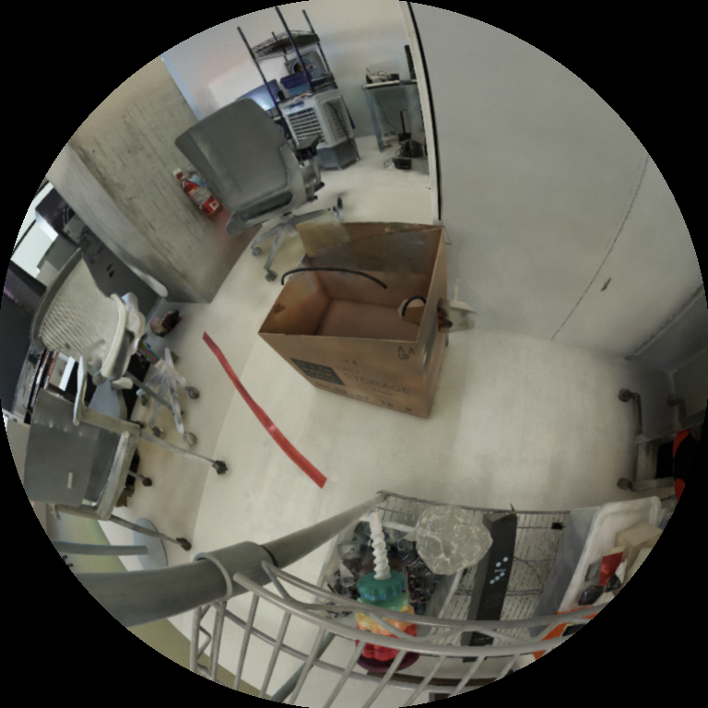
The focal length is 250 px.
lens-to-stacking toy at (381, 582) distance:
32.6 cm
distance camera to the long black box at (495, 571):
32.9 cm
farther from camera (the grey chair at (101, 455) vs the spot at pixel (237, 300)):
The spot at pixel (237, 300)
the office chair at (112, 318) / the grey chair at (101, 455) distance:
56.2 cm
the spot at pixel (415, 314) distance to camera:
55.8 cm
